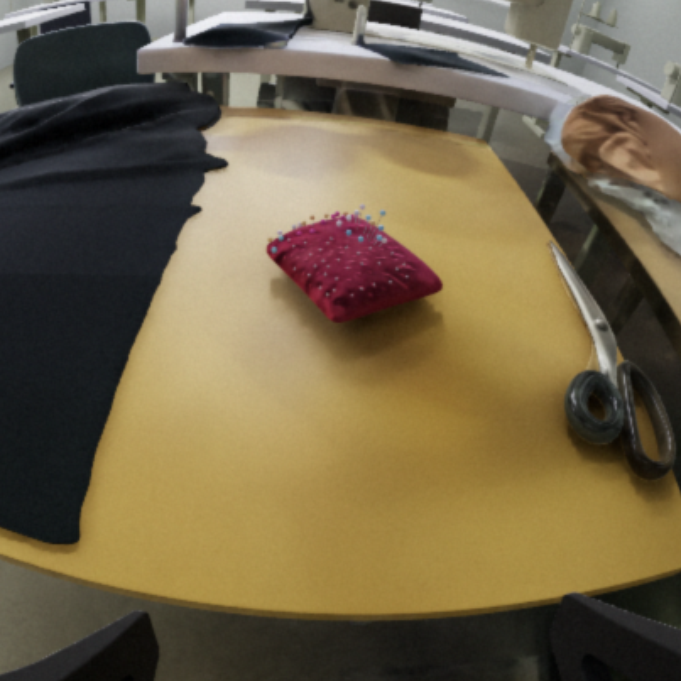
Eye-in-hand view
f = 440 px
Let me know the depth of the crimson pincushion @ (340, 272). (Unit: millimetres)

Approximately 256 mm

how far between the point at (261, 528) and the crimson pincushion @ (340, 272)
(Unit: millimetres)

Approximately 149 mm

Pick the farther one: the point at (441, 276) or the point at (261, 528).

The point at (441, 276)

